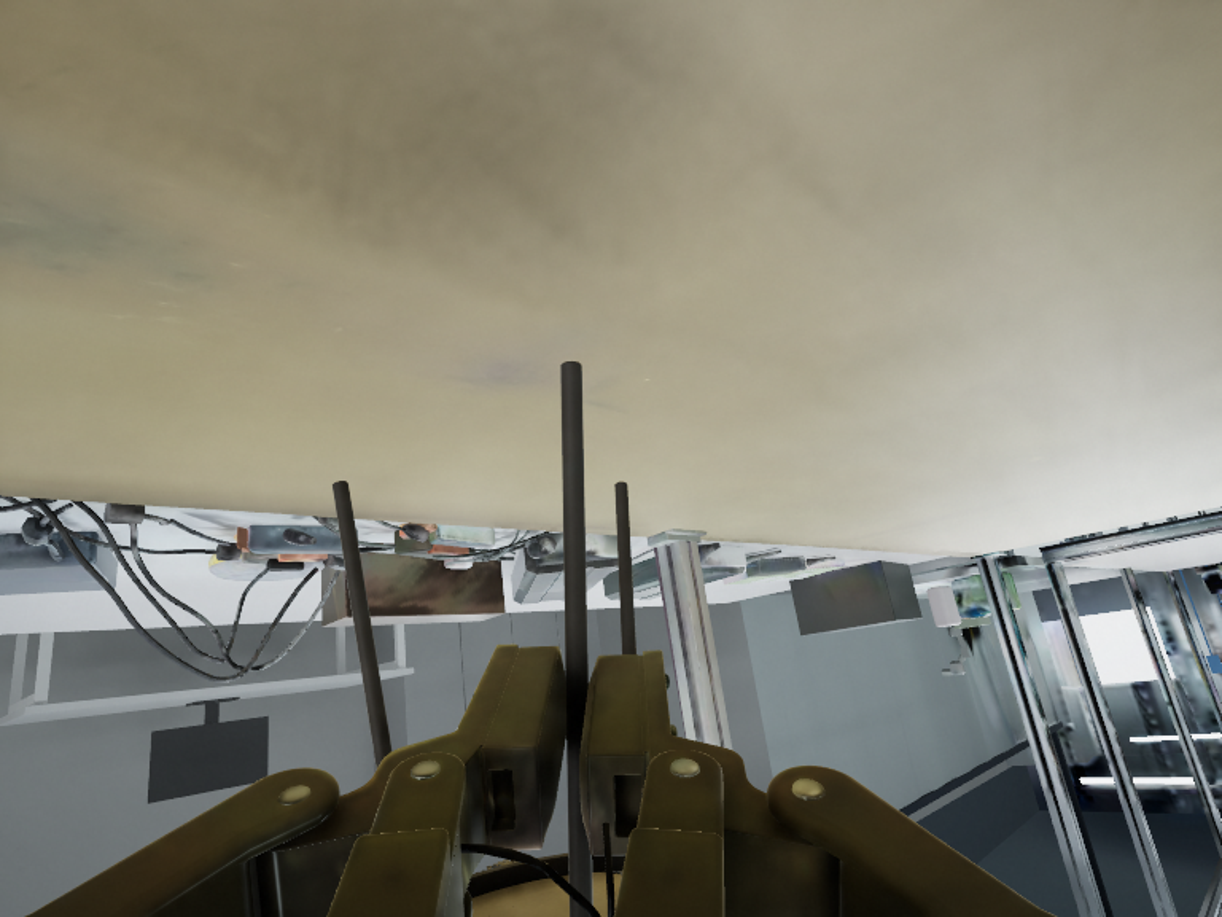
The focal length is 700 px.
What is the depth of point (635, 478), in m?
0.623
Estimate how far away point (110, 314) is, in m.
0.281
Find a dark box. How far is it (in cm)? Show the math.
Location: (874, 586)
Opposite edges: (794, 607), (914, 587)
Apparent size = sqrt((914 - 794)**2 + (607 - 587)**2) = 122 px
Actual size ~ 30.9 cm
Distance = focal length * actual size / apparent size = 700 * 30.9 / 122 = 177.3 cm
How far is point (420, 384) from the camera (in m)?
0.381
